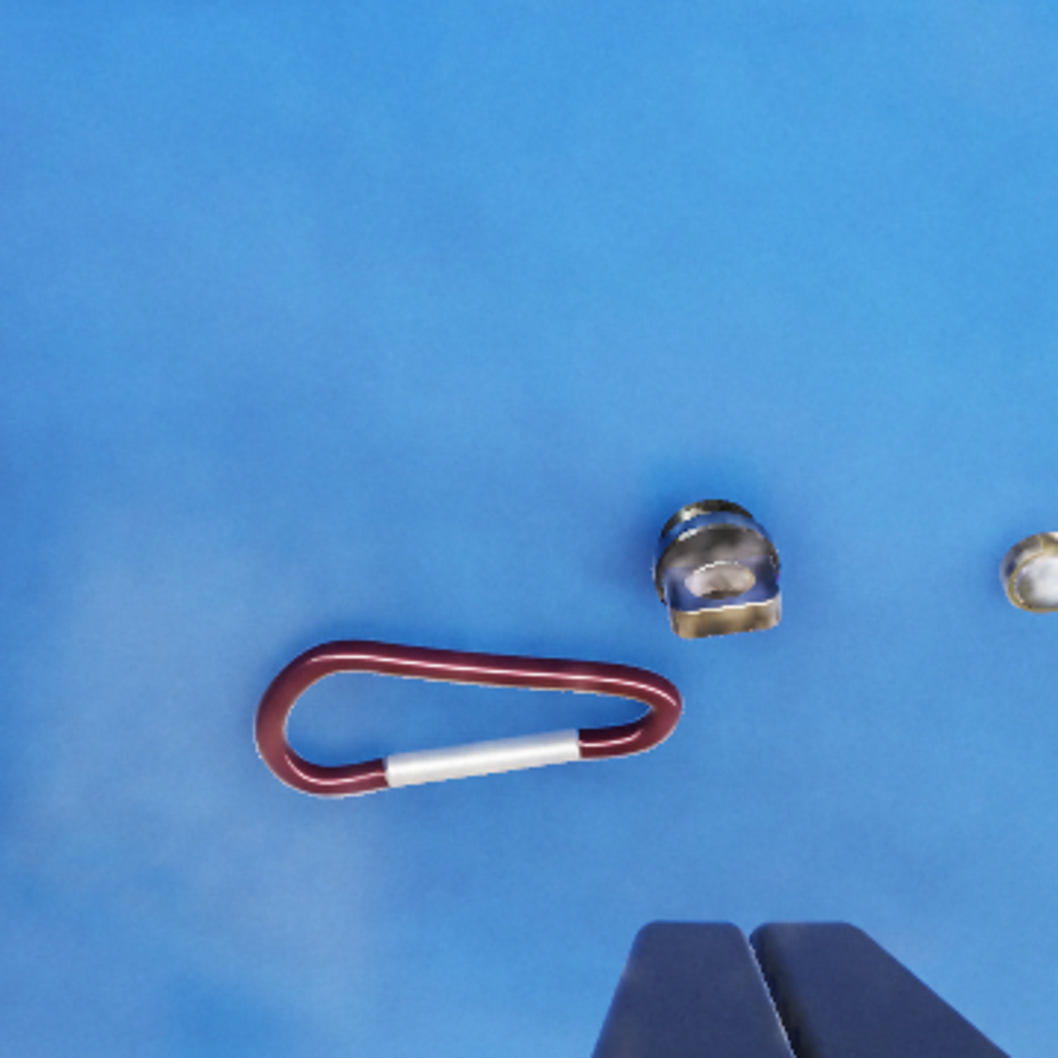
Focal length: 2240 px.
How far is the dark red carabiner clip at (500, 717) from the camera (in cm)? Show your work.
Real span ≈ 4.5 cm
Endpoints: (253, 717), (678, 717)
Apparent span = 678 − 253 = 425 px
Distance = focal length × real span / apparent span = 2240 × 4.5 / 425 = 23.7 cm
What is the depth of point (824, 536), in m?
0.228
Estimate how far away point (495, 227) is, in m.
0.207
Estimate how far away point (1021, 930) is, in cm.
26.3
